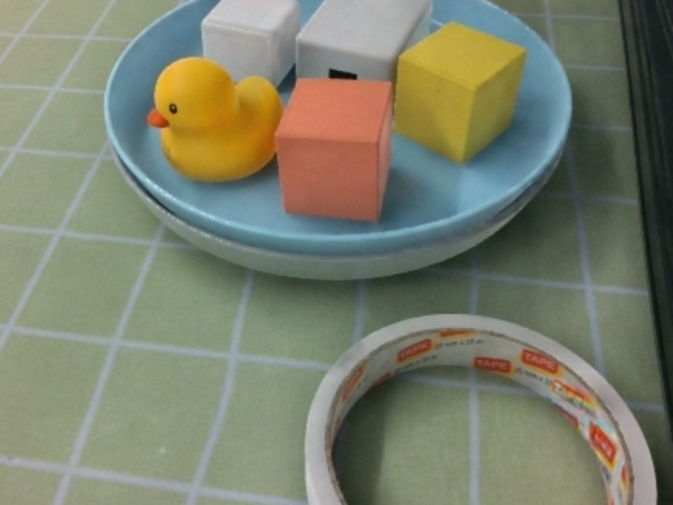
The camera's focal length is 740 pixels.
Question: the depth at the point at (220,365)? Reply in plain English.
Answer: Its depth is about 24.0 cm.

Question: Estimate the camera's range to the yellow cube at (450,93). Reply in plain English.
Answer: 27.3 cm, roughly.

Question: What depth would a depth sensor at the camera report for the white tape roll at (493,345)? Reply in plain English.
Answer: Maybe 23.2 cm.

Question: Give the depth of the yellow rubber duck at (191,107) relative to the camera. Reply in plain English.
Answer: The camera is 25.8 cm from the yellow rubber duck at (191,107).

Question: Tell me the distance from the viewpoint to the orange cube at (330,150). Reply in plain English.
Answer: I'd say 24.5 cm.

Question: Work out how much farther the point at (233,28) lies from the camera than the point at (216,454) does. Reply in plain English.
Answer: It's 8.8 cm farther away.

